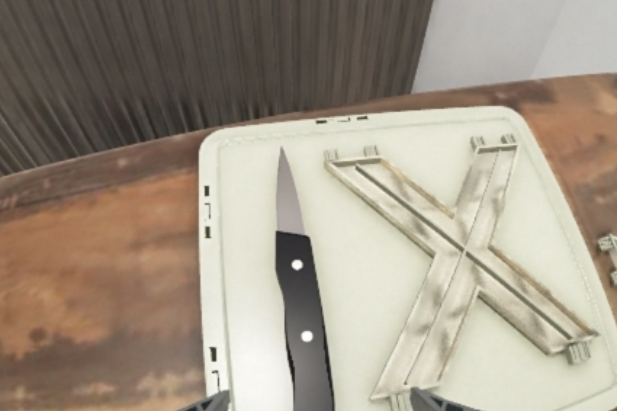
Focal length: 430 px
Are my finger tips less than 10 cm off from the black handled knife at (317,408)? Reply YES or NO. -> YES
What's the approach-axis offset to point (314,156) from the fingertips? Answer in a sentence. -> In the pointing direction, the distance still to close between the jaws and point (314,156) is 17.8 cm.
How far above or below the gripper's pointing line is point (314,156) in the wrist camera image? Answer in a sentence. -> Seen from the wrist camera, point (314,156) sits off the gripper axis vertically, at 6.9 cm up.
